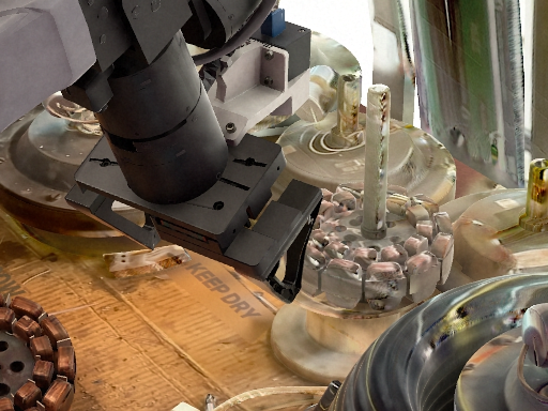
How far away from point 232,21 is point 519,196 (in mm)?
636

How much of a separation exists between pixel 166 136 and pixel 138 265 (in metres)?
0.609

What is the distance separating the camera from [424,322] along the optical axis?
4.364 feet

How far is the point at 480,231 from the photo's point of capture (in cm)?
153.1

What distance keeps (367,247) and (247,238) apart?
43.7cm

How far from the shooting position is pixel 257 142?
1037mm

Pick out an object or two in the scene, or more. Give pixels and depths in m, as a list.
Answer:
- small flat strip (162, 259): 1.590 m
- stator (400, 233): 1.468 m

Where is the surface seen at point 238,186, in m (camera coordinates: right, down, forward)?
(-0.019, -0.010, 1.024)

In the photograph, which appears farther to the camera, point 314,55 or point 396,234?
point 314,55

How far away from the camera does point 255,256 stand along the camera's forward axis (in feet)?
3.328

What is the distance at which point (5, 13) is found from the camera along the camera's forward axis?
0.864m

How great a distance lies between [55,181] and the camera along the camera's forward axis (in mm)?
1593

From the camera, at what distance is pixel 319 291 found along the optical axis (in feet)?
4.720

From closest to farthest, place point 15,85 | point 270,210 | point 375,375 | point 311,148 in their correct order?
point 15,85 → point 270,210 → point 375,375 → point 311,148

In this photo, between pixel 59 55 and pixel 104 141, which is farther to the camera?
pixel 104 141

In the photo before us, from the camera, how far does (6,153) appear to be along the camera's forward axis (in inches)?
64.50

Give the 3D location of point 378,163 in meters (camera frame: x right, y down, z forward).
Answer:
(0.076, -0.031, 1.426)

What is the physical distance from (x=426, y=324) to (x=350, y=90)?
0.340 metres
